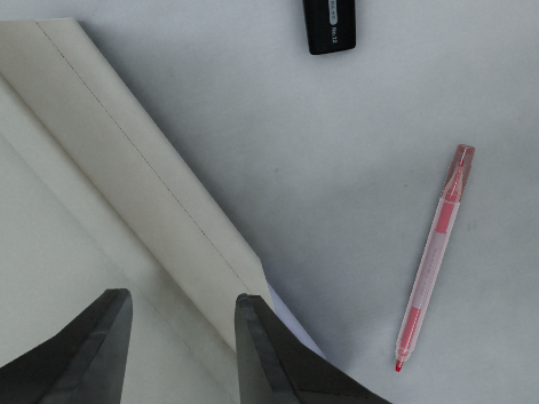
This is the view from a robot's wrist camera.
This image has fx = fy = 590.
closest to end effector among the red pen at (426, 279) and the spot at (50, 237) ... The spot at (50, 237)
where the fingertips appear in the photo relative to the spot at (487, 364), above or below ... Above
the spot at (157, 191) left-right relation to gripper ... Left
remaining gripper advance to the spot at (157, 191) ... 72 mm
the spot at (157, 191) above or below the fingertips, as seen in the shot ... Above
